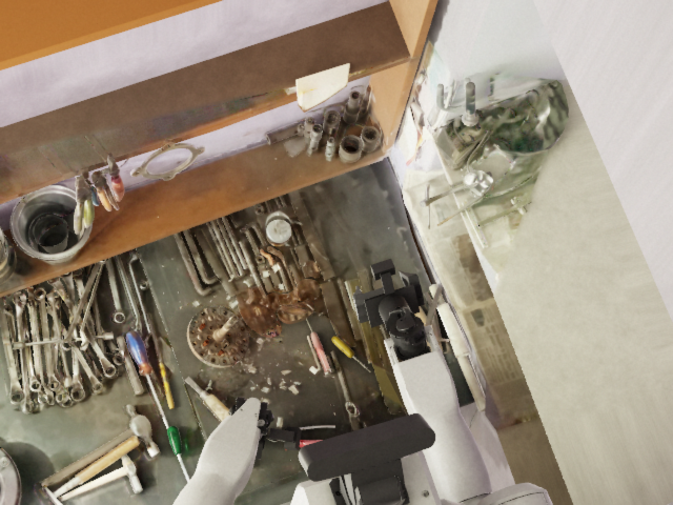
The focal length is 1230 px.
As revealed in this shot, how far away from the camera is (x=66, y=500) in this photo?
2.47 meters

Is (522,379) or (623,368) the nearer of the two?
(623,368)

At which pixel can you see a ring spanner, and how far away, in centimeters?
(25,389), 252.4 centimeters

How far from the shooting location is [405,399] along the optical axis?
228.0 cm

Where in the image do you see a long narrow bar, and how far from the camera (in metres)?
(354, 321), 2.674 metres

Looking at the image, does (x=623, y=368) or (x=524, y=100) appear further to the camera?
(x=524, y=100)

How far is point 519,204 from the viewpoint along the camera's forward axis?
7.942 ft

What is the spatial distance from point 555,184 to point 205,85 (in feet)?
2.35

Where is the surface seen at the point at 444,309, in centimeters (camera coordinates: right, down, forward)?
(23.3, 12.4, 267.2)

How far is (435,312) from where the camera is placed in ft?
8.79

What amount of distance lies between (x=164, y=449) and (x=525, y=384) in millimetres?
747

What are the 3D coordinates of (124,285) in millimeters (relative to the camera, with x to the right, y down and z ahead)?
(-456, 71, 2659)

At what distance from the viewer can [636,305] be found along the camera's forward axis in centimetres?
236.7

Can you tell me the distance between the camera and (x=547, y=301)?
7.706 ft

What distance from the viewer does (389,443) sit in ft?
5.20

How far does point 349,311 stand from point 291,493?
41.4 cm

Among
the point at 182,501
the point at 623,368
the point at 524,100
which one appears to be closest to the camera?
the point at 182,501

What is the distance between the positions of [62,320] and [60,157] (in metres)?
0.51

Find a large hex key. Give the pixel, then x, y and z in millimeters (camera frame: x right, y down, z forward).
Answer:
[202,271], at (-290, 42, 2672)

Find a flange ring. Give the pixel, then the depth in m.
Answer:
(165,148), 2.265 m

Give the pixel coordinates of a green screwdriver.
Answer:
[176, 445]

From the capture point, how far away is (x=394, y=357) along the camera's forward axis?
2293 mm
